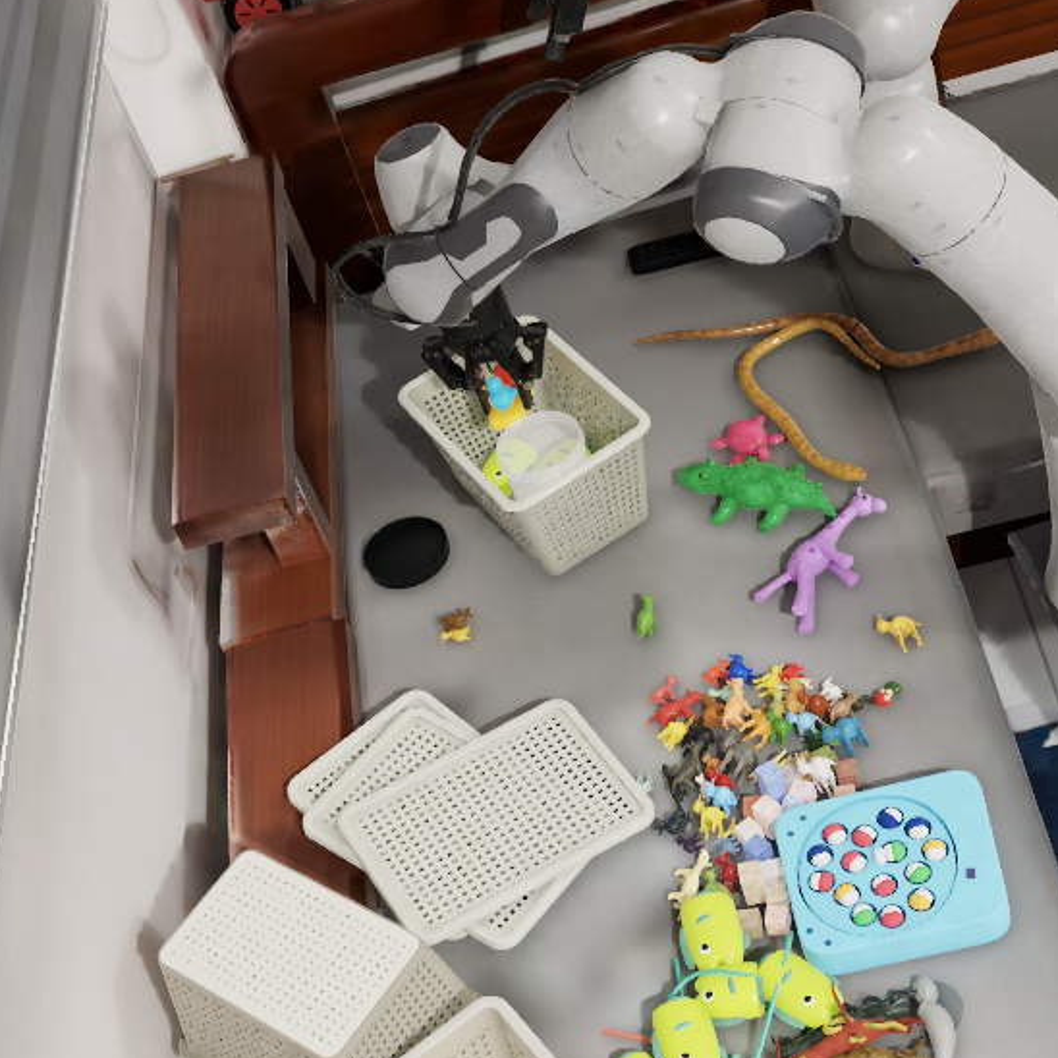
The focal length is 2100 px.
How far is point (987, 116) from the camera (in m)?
2.599
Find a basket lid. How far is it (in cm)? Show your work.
Position in the image: (473, 914)
Edge pixels: (374, 884), (611, 753)
Size in the image = √((611 - 374)² + (884 - 753)²) = 271 px
Real size ≈ 26.1 cm
Distance from the camera = focal length · real size / size in the image = 2100 · 26.1 / 271 = 202.3 cm
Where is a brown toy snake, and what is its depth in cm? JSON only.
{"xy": [732, 331], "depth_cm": 241.4}
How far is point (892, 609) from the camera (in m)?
2.077
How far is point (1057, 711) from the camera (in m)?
2.460
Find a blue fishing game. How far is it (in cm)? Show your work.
Position in the image: (956, 877)
Edge pixels: (789, 898), (995, 850)
Size in the image = √((995 - 789)² + (898 - 850)²) = 212 px
Real size ≈ 18.1 cm
Distance from the camera = focal length · real size / size in the image = 2100 · 18.1 / 212 = 179.3 cm
